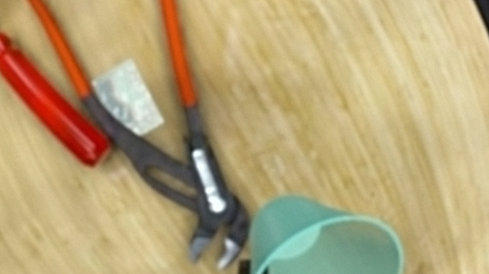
**Along the tool's pointing axis, how far past the tip is the pliers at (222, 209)? Answer in cm. Roughly is fine. Tell me briefly.**
4 centimetres.

**By how much, and which way, is the pliers off to the side of the gripper? Answer in cm. Roughly is fine. Tell me briefly.**
Around 2 centimetres to the left.

**wrist view, how much up or down to line the jaws with the pliers? Answer in cm. Roughly is fine. Tell me briefly.**
Estimate: 2 centimetres up.

